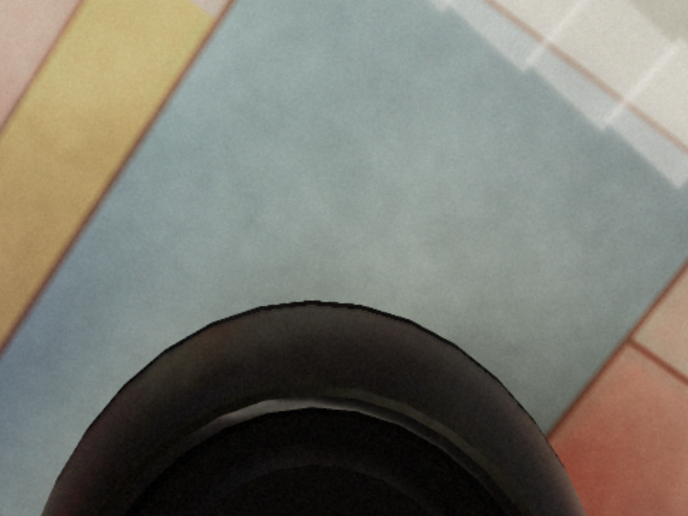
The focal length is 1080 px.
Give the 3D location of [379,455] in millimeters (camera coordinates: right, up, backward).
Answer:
(2, -13, -70)

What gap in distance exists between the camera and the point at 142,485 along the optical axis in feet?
0.224

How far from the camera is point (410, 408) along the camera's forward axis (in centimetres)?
6.8

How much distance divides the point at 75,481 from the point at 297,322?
0.060ft

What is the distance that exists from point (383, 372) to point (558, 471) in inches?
0.62

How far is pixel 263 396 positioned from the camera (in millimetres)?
67

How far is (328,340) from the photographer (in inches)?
2.72

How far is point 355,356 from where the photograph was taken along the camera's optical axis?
0.069 meters

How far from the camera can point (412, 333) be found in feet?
0.236

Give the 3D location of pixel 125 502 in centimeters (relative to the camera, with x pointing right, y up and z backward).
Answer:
(-1.4, -1.6, -6.9)

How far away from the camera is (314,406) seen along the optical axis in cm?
6.7

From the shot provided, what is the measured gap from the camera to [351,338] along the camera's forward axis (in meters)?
0.069

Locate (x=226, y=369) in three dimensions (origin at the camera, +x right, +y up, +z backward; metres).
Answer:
(-0.008, -0.007, -0.069)

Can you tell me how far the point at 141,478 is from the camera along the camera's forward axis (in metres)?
0.068
